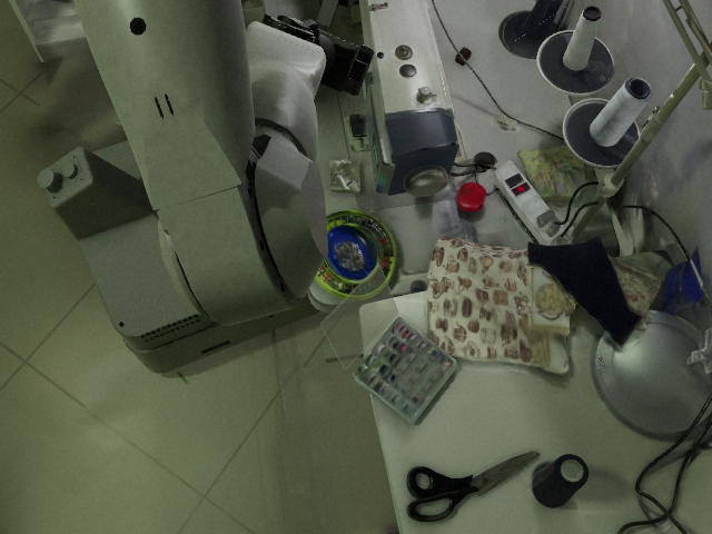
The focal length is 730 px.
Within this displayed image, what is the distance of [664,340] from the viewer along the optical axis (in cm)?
110.7

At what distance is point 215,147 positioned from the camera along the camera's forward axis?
0.47m

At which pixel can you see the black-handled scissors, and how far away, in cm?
(455, 488), 103.5 cm

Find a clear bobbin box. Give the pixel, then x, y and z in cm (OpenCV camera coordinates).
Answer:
(406,374), at (7.6, 16.1, 109.9)

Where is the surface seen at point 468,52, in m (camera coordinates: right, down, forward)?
(0.215, -0.408, 1.399)

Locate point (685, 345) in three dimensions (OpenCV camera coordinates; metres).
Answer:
(0.498, 0.119, 1.108)

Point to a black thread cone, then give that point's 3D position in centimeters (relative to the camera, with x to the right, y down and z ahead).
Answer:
(565, 477), at (26.8, 26.9, 93.6)

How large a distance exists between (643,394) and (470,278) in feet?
1.01

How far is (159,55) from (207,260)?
0.13 metres

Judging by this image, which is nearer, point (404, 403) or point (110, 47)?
point (110, 47)

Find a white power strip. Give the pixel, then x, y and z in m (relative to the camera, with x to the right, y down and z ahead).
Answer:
[535, 208], at (0.308, -0.100, 1.257)

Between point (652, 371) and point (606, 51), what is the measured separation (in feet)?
1.69

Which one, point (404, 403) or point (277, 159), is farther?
point (404, 403)

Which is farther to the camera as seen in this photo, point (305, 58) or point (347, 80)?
point (347, 80)

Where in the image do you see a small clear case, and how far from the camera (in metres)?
[345, 168], 1.297 metres

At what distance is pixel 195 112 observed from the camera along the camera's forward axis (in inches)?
18.29

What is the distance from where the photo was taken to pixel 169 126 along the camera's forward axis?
1.536 feet

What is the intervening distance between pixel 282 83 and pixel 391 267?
587 millimetres

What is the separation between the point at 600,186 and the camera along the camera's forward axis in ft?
3.67

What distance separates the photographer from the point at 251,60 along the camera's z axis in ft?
2.42

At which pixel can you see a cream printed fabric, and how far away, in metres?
(540, 324), 1.112 metres

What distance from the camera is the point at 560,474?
0.94 metres

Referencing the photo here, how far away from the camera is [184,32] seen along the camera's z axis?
1.513 ft
